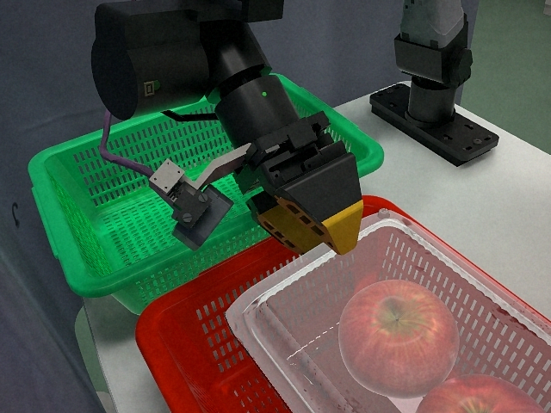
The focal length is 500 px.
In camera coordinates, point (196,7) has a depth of 33.4 cm.
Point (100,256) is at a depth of 55.1 cm.
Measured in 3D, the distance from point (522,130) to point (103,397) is 176.2 cm.
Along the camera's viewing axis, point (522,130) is 196.9 cm out.
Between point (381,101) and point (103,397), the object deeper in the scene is point (103,397).
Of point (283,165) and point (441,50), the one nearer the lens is point (283,165).
